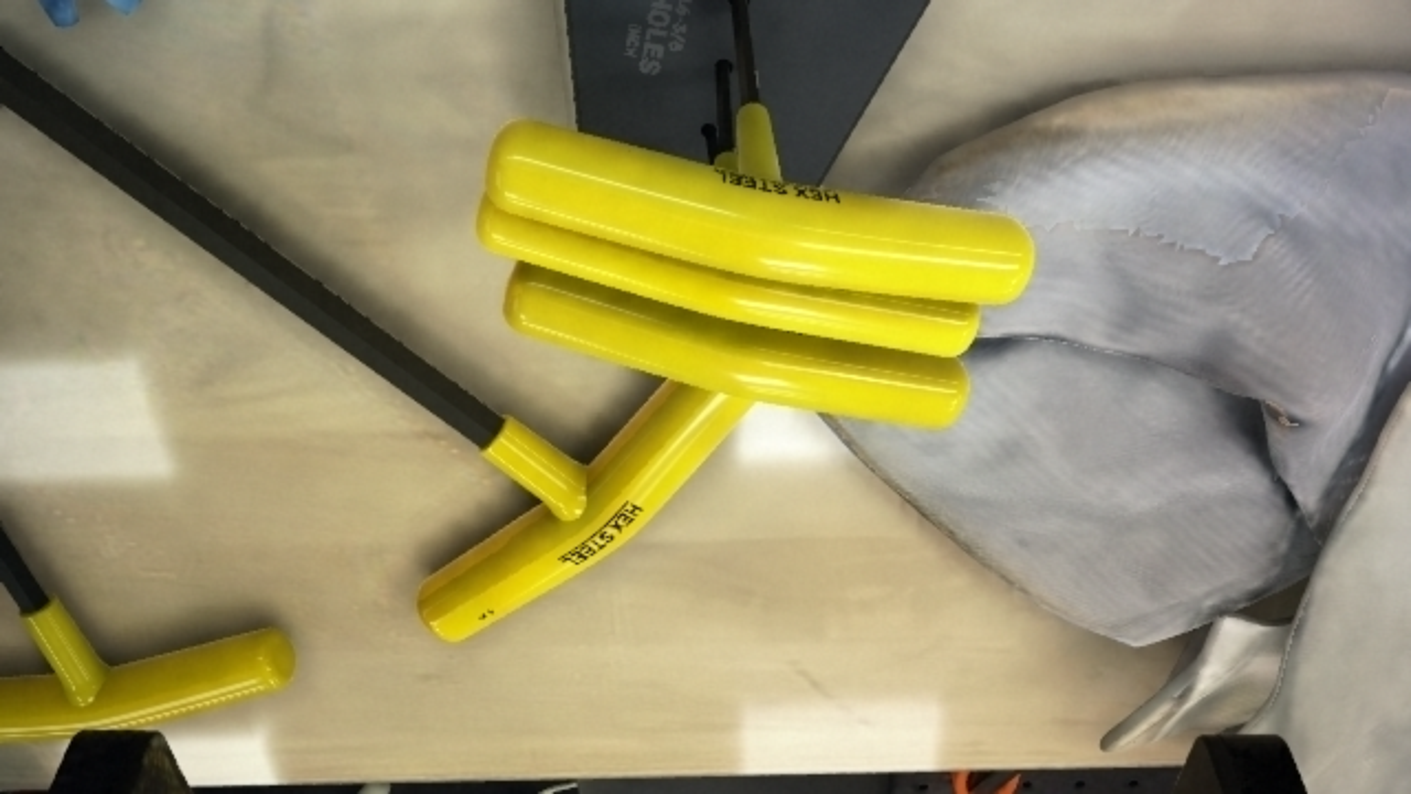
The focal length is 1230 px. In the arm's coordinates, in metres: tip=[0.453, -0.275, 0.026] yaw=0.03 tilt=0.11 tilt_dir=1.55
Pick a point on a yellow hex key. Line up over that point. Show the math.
Yellow hex key: pixel (726, 217)
Spot straight below the gripper: (689, 289)
Gap right in the image ~ 0.005 m
Gap up in the image ~ 0.014 m
Image right, in the arm's axes = (cos(yaw), sin(yaw)) = (cos(0.03), sin(0.03)) = (1.000, 0.030)
Image up, in the arm's axes = (-sin(yaw), cos(yaw)) = (-0.030, 1.000)
Move = gap right * image right + gap up * image up = 0.005 * (1.000, 0.030) + 0.014 * (-0.030, 1.000) = (0.005, 0.014) m
New position = tip + move = (0.453, -0.275) + (0.005, 0.014) = (0.458, -0.261) m
Distance to move = sqrt(0.005**2 + 0.014**2) = 0.015 m
Lined up already (within 0.02 m)? 0.015 < 0.02, so yes
